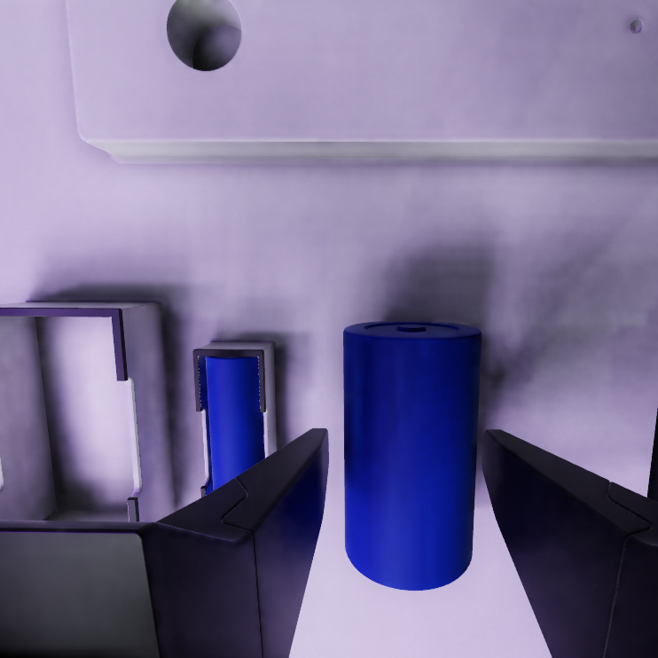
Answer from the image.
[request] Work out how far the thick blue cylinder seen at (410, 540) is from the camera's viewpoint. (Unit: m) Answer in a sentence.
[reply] Its depth is about 0.092m.
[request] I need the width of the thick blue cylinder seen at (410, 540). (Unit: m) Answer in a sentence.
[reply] It measures about 0.031m.
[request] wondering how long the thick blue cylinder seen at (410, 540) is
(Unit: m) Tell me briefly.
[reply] around 0.060m
